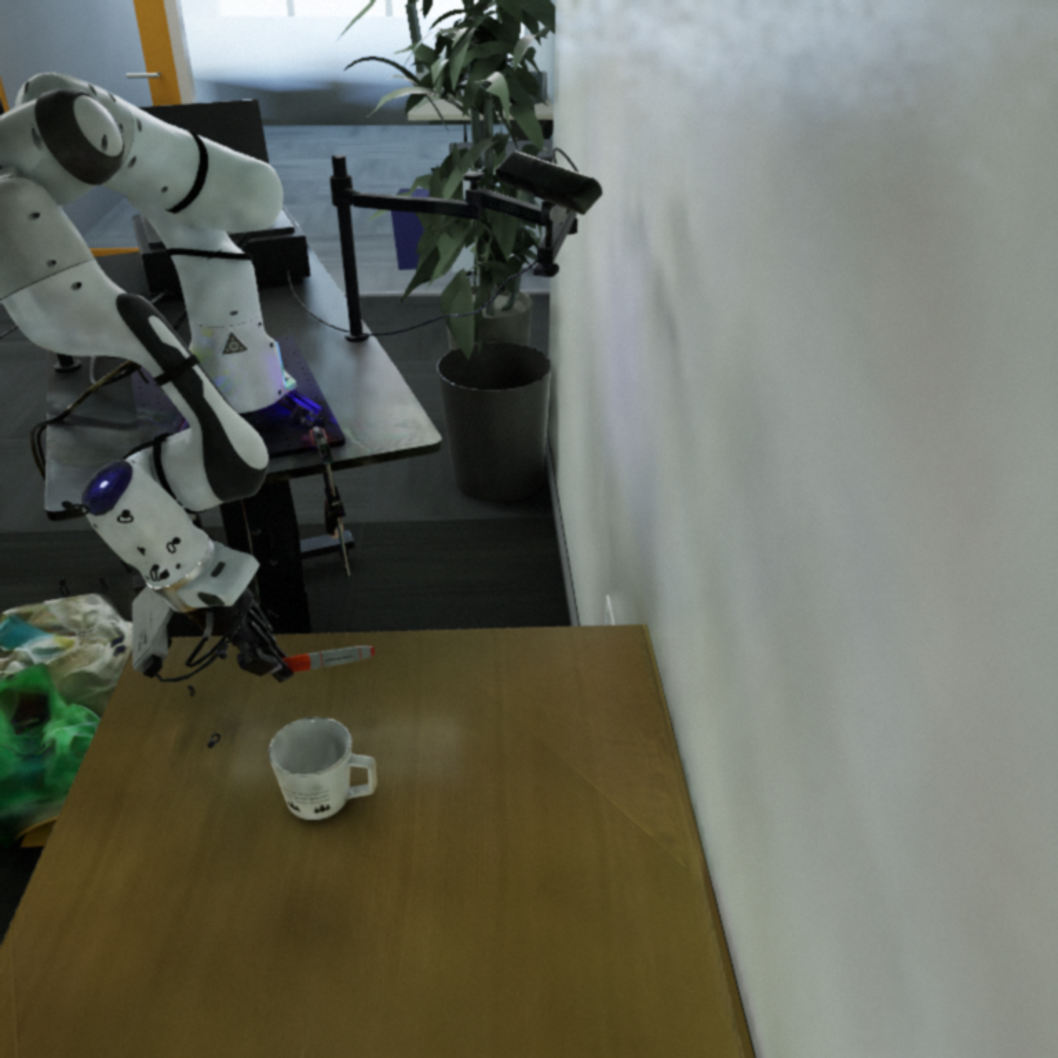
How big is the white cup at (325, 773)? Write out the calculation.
True size ≈ 11.4 cm
Edges: (300, 720), (342, 806)
Apparent size = √((342 - 300)² + (806 - 720)²) = 96 px
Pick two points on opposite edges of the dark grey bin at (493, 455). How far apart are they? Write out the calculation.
True size ≈ 54.3 cm
Edges: (493, 341), (493, 502)
Apparent size = 502 - 341 = 161 px
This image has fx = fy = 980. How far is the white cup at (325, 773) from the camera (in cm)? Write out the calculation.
Depth = focal length · true size / apparent size = 980 · 11.4 / 96 = 116.4 cm
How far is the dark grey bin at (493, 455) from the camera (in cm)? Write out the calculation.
Depth = focal length · true size / apparent size = 980 · 54.3 / 161 = 330.5 cm
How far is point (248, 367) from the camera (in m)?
1.536
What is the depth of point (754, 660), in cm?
92.6
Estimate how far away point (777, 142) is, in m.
0.816
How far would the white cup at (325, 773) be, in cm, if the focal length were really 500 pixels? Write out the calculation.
Depth = focal length · true size / apparent size = 500 · 11.4 / 96 = 59.4 cm
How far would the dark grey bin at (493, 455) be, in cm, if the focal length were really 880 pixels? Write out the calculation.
Depth = focal length · true size / apparent size = 880 · 54.3 / 161 = 296.8 cm
